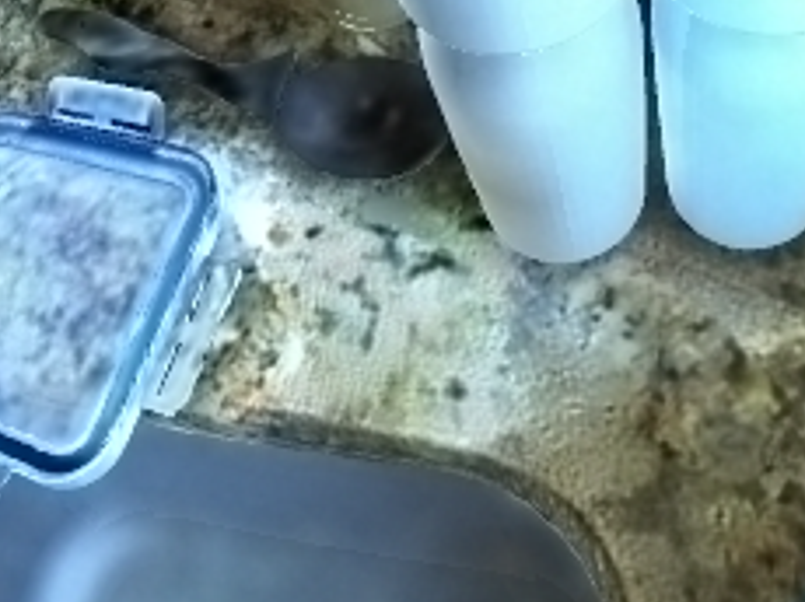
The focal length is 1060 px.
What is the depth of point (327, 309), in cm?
45.0
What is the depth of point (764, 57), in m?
0.299
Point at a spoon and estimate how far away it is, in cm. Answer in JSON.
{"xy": [372, 120], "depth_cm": 48.7}
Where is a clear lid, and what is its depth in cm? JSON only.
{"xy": [29, 379], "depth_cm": 46.6}
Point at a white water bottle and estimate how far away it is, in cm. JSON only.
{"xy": [530, 131], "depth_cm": 33.6}
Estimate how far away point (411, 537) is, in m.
0.603
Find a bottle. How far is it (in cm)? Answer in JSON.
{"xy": [785, 54], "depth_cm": 29.7}
